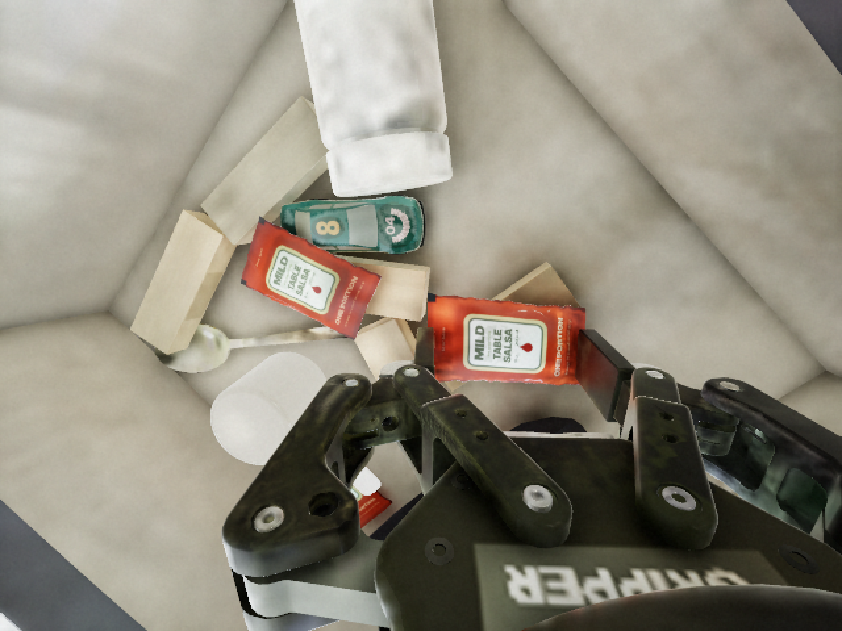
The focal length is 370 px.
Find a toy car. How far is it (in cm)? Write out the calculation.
Location: (334, 230)
Opposite edges: (280, 224), (425, 224)
Apparent size = 425 - 280 = 145 px
True size ≈ 7.1 cm
Distance from the camera = focal length × true size / apparent size = 370 × 7.1 / 145 = 18.1 cm
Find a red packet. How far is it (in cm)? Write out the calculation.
Location: (516, 339)
Opposite edges: (504, 382), (506, 301)
Apparent size = √((506 - 504)² + (382 - 301)²) = 81 px
True size ≈ 3.6 cm
Distance from the camera = focal length × true size / apparent size = 370 × 3.6 / 81 = 16.4 cm
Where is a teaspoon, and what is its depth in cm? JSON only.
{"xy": [208, 354], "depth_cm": 22.2}
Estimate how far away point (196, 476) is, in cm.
20.4
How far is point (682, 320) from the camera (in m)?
0.176
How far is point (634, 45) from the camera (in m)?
0.109
